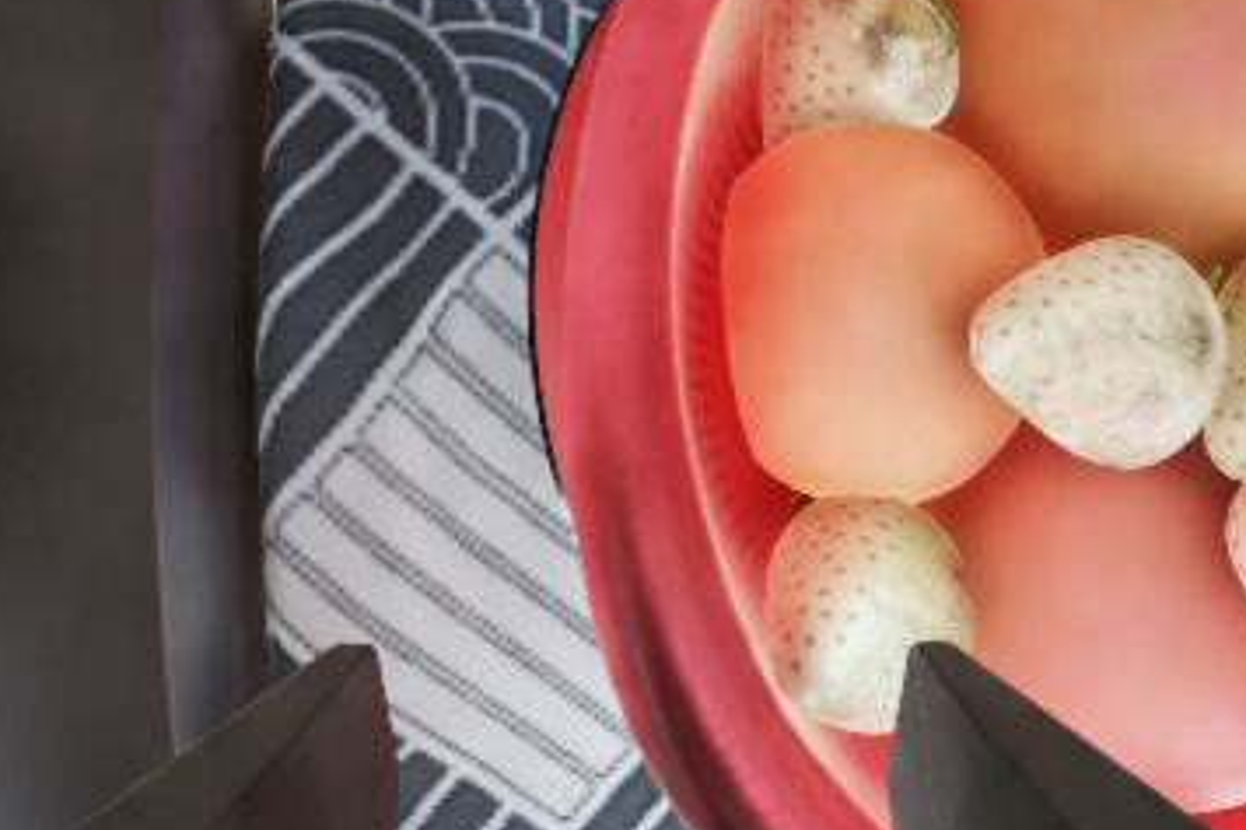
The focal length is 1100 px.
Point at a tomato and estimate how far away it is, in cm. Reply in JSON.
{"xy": [894, 383], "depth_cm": 12.3}
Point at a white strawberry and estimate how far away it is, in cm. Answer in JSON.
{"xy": [831, 54], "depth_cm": 13.1}
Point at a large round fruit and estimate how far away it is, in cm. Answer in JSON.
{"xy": [1139, 64], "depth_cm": 11.4}
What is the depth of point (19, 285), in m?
0.108
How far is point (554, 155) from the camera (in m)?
0.146
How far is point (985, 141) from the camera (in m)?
0.134
